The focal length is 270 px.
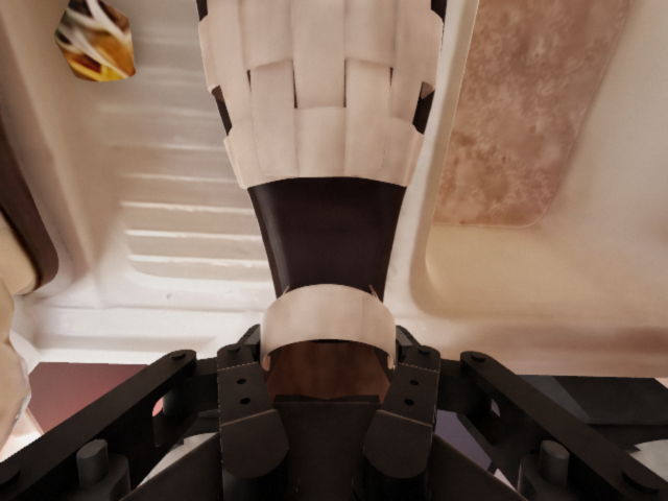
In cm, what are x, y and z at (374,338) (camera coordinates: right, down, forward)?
(1.5, 3.2, 9.8)

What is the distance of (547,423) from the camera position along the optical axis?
0.224 ft

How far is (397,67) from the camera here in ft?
0.265

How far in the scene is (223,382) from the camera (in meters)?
0.075

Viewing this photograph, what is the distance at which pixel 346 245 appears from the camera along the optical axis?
146mm

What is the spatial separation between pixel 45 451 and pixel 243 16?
4.66 inches

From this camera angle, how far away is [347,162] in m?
0.083

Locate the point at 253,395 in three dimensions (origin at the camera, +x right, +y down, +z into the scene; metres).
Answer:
(-0.021, 0.038, 0.070)

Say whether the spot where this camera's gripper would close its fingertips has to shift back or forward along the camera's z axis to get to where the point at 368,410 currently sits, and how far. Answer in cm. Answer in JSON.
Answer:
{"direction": "back", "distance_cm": 7.4}

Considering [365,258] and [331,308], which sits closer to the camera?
[331,308]

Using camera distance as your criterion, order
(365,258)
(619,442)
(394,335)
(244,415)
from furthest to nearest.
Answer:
(619,442), (365,258), (394,335), (244,415)

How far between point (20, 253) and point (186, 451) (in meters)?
0.210

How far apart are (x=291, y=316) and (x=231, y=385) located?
3.0cm

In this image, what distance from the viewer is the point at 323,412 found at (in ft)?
0.237

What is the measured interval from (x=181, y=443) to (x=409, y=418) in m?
0.292

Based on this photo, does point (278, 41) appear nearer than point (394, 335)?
Yes

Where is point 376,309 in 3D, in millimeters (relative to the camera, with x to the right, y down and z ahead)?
(16, 22, 102)

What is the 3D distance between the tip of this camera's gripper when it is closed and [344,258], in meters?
0.043

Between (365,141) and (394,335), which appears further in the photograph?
(394,335)

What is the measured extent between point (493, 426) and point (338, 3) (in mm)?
140

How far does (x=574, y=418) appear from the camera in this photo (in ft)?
0.231

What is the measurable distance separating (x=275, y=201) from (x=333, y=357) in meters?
0.102

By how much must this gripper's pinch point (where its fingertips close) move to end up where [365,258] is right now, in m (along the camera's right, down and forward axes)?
(0.021, -0.041, 0.002)

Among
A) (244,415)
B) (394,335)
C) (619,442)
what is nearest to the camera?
(244,415)

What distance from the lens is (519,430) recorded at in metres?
0.074

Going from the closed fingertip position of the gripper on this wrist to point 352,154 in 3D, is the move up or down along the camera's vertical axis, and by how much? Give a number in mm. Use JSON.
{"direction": "up", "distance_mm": 75}

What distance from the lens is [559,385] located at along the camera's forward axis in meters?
0.335
